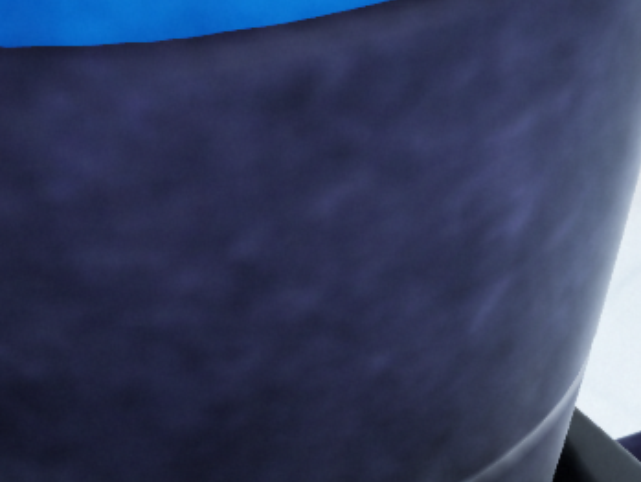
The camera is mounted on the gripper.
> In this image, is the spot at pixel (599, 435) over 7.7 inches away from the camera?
No
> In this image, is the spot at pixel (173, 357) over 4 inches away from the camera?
No
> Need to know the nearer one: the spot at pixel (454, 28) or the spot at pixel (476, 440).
spot at pixel (454, 28)
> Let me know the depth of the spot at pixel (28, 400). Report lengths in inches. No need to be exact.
2
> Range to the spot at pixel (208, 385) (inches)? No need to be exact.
2
